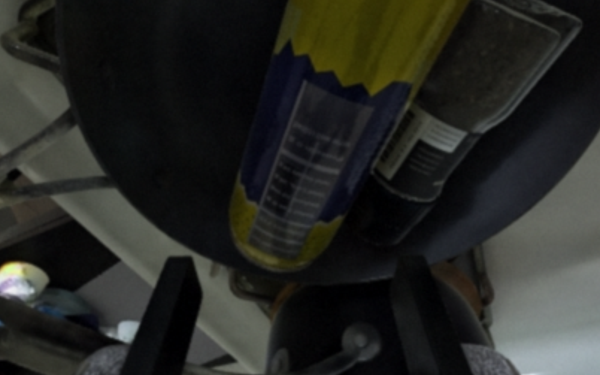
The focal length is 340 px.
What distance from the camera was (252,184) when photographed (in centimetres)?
14.4

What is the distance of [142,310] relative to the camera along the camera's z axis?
66.1 centimetres

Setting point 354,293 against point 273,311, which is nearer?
point 354,293

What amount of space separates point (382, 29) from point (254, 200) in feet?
0.27

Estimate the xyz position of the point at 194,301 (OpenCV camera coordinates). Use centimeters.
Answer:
(-3.3, 3.5, 10.6)

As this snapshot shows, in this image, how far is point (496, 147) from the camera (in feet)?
0.57

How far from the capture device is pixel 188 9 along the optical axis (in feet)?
0.47

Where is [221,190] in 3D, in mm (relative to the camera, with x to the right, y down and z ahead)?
(-46, 2, 197)

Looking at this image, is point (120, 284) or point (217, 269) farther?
point (120, 284)

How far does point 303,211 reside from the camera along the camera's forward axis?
140 mm

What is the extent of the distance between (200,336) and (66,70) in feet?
2.35

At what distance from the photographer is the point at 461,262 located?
32.6cm

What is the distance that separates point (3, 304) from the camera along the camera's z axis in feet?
0.26

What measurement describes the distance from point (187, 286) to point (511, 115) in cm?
16.4

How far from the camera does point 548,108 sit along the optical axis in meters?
0.15

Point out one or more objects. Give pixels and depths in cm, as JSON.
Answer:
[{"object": "grate", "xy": [15, 33], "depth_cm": 16.4}]

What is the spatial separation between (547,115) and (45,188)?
0.22 meters

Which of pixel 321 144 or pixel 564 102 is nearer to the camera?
pixel 321 144
